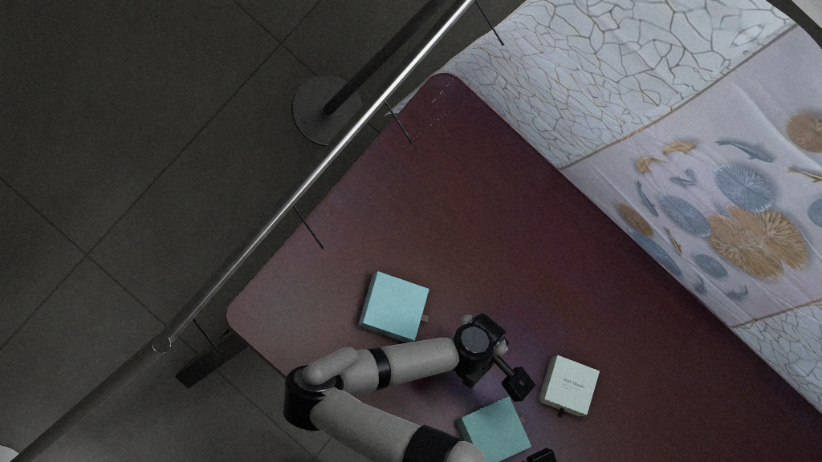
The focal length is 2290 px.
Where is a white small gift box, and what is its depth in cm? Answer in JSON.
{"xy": [571, 396], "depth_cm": 386.6}
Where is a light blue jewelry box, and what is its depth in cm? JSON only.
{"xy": [486, 428], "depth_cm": 381.2}
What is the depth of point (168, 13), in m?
4.612
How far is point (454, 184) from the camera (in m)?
3.919
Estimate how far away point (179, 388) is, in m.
4.469
